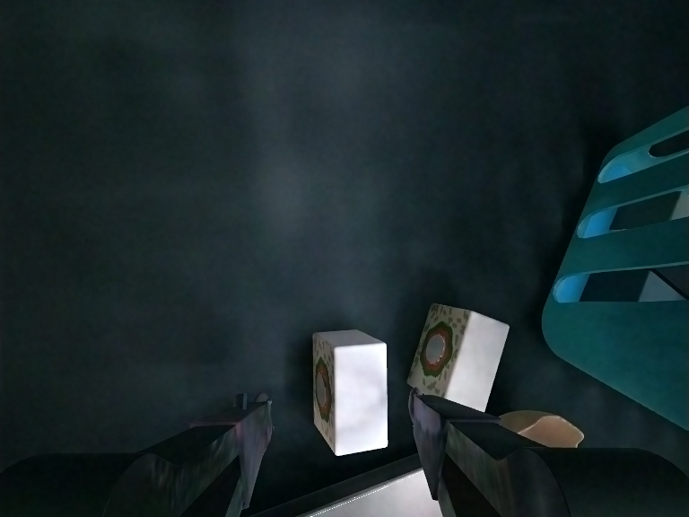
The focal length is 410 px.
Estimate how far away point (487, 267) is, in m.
0.191
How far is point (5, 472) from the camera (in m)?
0.061
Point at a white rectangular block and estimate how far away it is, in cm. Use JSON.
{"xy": [357, 424], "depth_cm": 13.9}
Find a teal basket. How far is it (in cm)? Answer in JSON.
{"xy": [590, 336], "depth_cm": 16.1}
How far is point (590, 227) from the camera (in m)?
0.209
